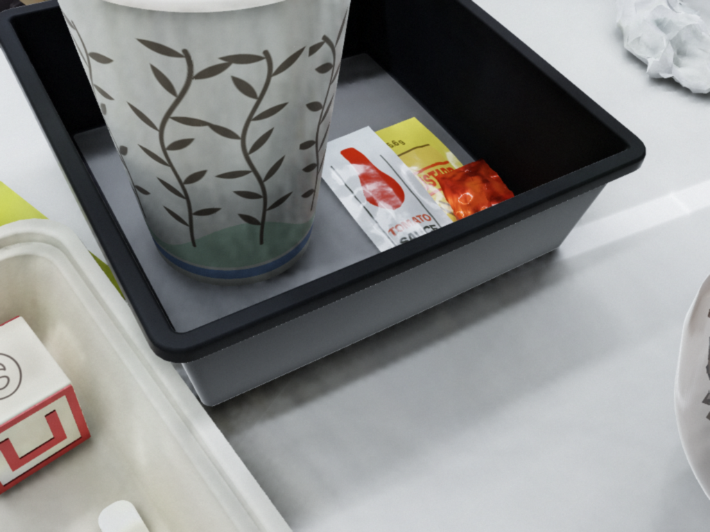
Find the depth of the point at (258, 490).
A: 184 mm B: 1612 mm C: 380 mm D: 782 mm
A: 184 mm

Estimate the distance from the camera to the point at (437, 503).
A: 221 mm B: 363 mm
A: 221 mm

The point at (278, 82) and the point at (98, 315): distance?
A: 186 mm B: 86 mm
B: 86 mm

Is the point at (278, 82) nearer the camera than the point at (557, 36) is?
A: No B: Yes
B: Yes

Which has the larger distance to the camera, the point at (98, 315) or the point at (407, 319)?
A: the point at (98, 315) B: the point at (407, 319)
B: the point at (407, 319)

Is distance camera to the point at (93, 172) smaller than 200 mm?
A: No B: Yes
A: No

